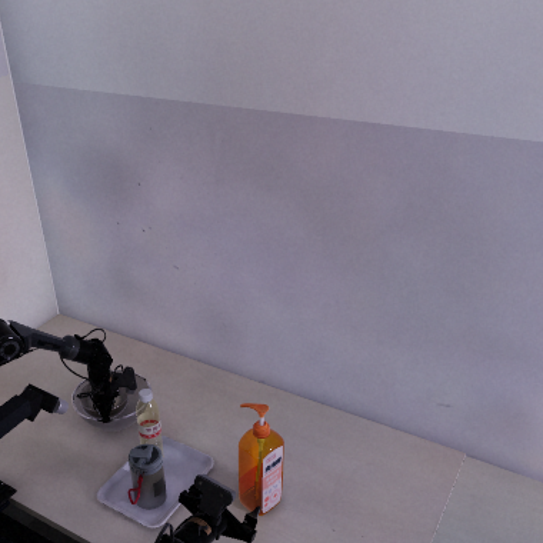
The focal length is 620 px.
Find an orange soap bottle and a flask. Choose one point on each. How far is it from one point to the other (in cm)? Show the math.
Orange soap bottle: pixel (263, 462), depth ≈ 132.6 cm
Flask: pixel (153, 476), depth ≈ 139.1 cm
Gap across the image ≈ 24.5 cm
Depth gap = 139.1 - 132.6 = 6.5 cm
Total distance = √(gap across the image² + depth gap²) = √(24.5² + 6.5²) = 25.3 cm
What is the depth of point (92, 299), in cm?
206.6
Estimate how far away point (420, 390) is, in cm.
154.2
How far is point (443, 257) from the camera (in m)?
1.341
